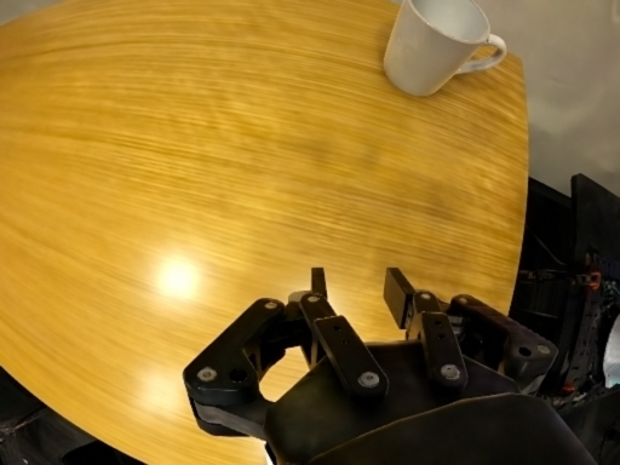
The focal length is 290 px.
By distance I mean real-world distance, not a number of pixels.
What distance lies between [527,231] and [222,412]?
1.519 m

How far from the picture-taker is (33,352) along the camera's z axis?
0.277 m

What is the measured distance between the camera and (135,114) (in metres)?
0.302

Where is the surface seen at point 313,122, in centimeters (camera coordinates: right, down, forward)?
(0.3, -12.3, 30.7)

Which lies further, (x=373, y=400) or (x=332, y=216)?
(x=332, y=216)

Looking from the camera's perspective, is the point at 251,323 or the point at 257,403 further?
the point at 251,323

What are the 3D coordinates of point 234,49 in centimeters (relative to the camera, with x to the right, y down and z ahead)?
(-9.8, -23.7, 31.0)

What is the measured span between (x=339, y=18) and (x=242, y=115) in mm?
198

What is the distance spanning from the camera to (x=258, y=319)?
4.24 inches

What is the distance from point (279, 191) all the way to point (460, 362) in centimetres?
25.4

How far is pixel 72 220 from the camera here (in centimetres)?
29.2

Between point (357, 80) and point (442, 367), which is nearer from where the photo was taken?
point (442, 367)

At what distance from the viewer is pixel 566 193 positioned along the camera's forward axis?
102.0cm

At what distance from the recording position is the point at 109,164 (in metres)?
0.297

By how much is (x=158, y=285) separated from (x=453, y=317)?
0.972ft

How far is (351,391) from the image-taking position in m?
0.069

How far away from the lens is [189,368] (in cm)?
7.6
